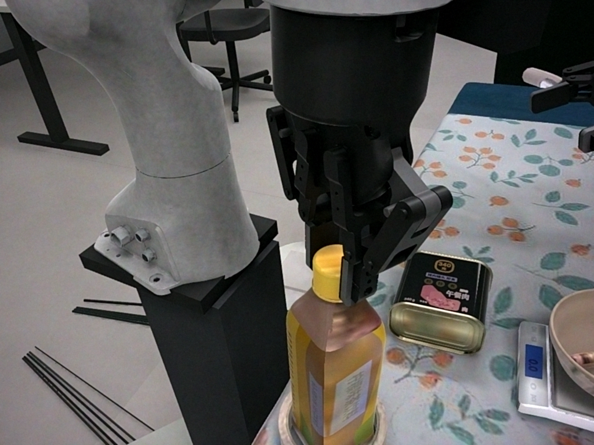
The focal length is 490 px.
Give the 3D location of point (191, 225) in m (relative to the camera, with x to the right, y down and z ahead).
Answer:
(-0.118, 0.004, 0.552)

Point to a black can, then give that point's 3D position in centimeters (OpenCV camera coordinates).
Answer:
(456, 313), at (15.2, 8.7, 46.7)

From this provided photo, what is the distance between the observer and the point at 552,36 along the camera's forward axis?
152.1 centimetres

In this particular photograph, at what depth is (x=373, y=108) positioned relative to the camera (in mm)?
210

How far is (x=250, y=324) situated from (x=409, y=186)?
474mm

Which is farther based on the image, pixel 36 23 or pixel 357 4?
pixel 36 23

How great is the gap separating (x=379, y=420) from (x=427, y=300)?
5.02 inches

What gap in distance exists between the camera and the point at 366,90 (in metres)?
0.204

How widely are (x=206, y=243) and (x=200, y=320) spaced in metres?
0.108

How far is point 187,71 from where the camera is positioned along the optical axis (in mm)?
459

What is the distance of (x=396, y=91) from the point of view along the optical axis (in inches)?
8.22

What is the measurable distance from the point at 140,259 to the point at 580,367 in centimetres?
48.7

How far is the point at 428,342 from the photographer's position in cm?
50.8

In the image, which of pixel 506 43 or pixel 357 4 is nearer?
pixel 357 4

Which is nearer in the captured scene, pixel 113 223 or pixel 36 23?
pixel 36 23

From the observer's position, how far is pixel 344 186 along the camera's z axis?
24.5 cm

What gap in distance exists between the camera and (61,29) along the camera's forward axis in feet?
1.220

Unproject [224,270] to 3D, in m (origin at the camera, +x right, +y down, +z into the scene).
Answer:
(-0.087, 0.057, 0.589)
